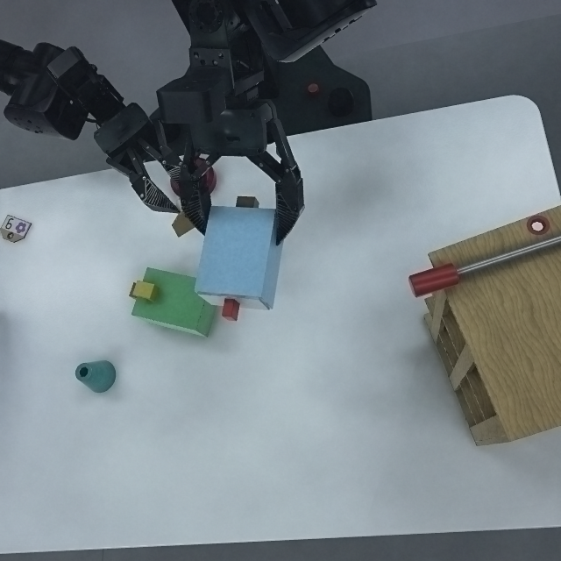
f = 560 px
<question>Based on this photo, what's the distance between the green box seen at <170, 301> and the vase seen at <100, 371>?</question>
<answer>14.9 centimeters</answer>
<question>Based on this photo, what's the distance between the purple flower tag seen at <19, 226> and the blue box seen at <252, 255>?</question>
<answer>54.7 centimeters</answer>
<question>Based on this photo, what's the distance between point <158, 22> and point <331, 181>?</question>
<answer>153.8 centimeters</answer>
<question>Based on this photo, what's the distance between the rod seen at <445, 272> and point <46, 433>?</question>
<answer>65.6 centimeters</answer>
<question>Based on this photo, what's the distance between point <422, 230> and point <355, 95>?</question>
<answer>74.4 centimeters</answer>
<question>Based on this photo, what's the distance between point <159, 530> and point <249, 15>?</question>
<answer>65.6 centimeters</answer>
